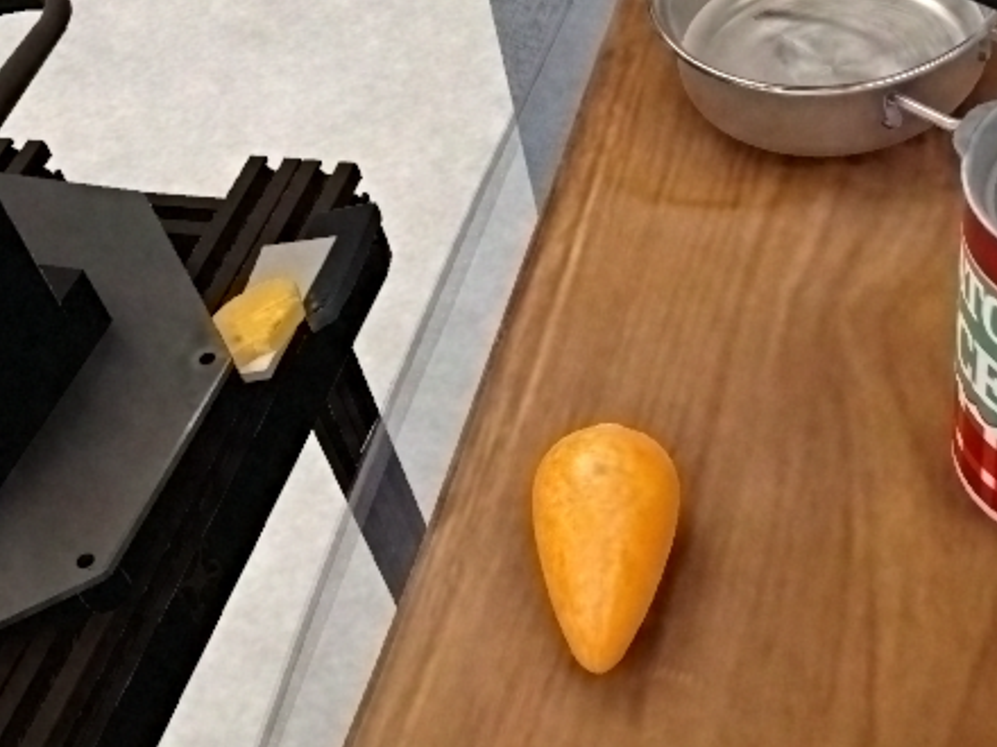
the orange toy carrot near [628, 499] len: 2.1 inches.
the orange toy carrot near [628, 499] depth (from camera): 12.8 inches.
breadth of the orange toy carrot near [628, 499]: 1.1 inches.
